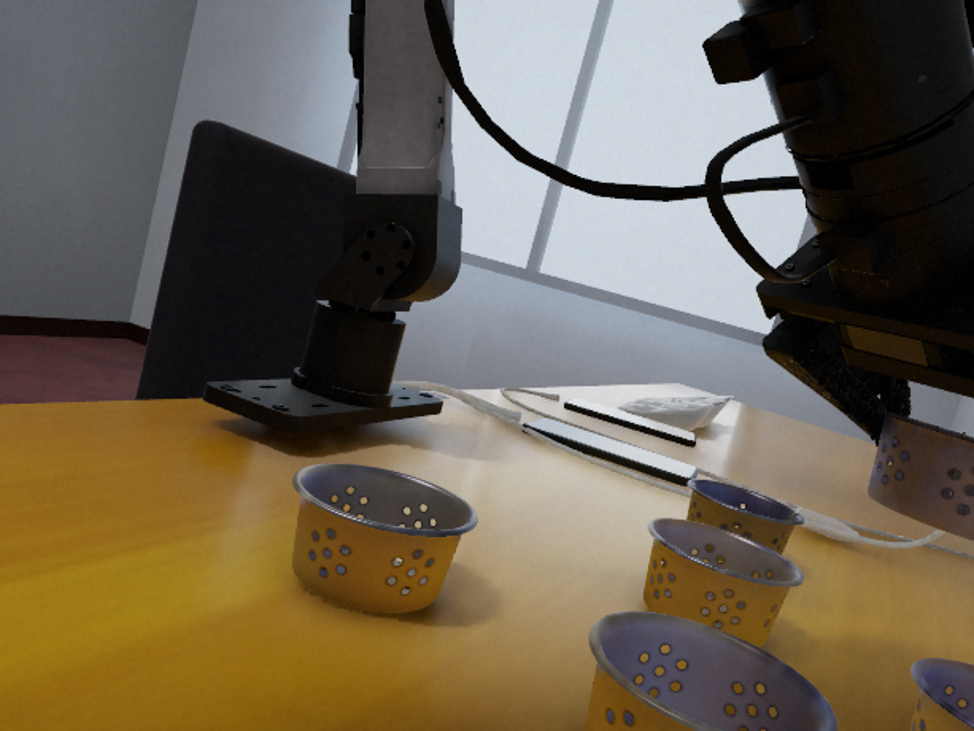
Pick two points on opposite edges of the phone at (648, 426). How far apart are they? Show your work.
Actual span ≈ 15.5 cm
Endpoints: (565, 401), (695, 441)
Span in the image = √((695 − 565)² + (441 − 401)²) = 136 px
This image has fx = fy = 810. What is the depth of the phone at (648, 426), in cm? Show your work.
Depth = focal length × actual span / span in the image = 810 × 15.5 / 136 = 92.3 cm
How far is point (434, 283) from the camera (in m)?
0.529
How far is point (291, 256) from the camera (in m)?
1.294
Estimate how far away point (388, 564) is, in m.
0.292
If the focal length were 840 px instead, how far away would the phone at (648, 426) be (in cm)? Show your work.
Depth = focal length × actual span / span in the image = 840 × 15.5 / 136 = 95.7 cm
